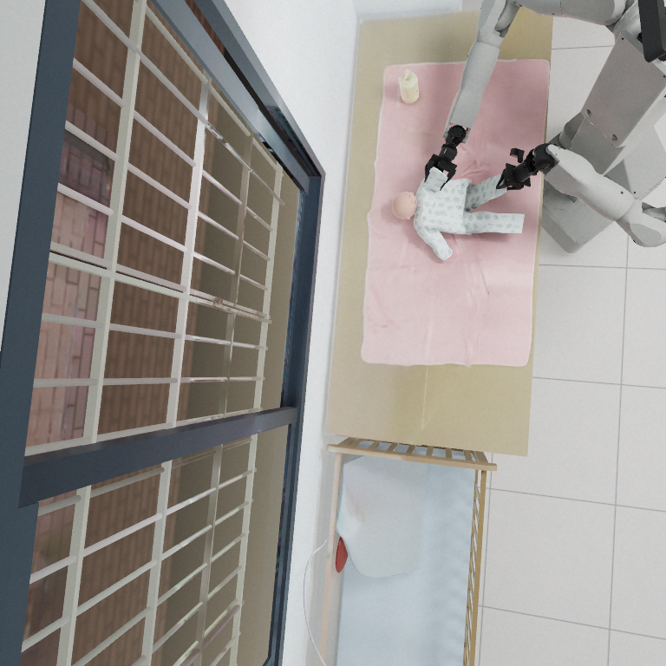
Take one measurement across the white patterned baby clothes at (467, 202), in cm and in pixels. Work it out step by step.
True span ≈ 36.2 cm
Opposite edges: (413, 222), (506, 189)
Span in the image = √((506 - 413)² + (222 - 189)²) = 99 px
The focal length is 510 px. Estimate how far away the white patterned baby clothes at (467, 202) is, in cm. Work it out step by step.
Distance from the camera = focal length × true span / span in the image = 510 × 36.2 / 99 = 186.5 cm
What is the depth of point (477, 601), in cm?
194.0
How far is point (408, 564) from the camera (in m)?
2.228
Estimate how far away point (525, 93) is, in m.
2.044
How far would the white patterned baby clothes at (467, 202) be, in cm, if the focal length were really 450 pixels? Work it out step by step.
Distance from the camera = focal length × true span / span in the image = 450 × 36.2 / 99 = 164.5 cm
